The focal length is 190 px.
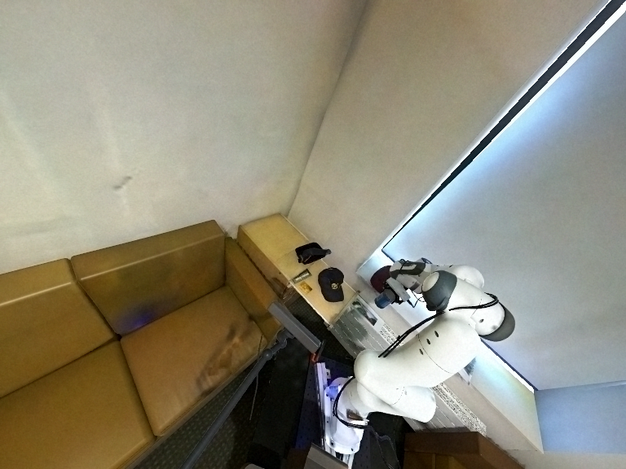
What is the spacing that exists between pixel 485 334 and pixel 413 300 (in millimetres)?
1017

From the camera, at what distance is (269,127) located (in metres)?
1.003

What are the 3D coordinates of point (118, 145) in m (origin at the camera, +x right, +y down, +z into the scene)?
(-0.660, -0.303, 0.649)

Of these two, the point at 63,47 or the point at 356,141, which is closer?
the point at 63,47

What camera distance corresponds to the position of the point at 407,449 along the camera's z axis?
1311 mm

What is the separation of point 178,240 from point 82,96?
2.044ft

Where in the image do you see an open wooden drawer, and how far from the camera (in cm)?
[324, 311], 119.5 cm

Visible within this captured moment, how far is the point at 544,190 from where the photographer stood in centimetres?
95.6

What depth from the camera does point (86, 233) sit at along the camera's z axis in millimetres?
761

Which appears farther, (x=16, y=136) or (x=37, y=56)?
(x=16, y=136)

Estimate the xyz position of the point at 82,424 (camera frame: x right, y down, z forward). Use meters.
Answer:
(-0.900, 0.744, 0.747)

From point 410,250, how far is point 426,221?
10.36 inches

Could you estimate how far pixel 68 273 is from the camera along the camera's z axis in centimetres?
73.3

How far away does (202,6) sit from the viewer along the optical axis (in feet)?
1.869

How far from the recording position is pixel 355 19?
927mm

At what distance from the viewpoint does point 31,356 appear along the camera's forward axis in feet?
2.433

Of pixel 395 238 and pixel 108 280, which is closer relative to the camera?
pixel 108 280

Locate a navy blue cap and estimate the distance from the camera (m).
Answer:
(333, 291), 1.271 m

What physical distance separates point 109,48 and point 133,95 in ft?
0.356
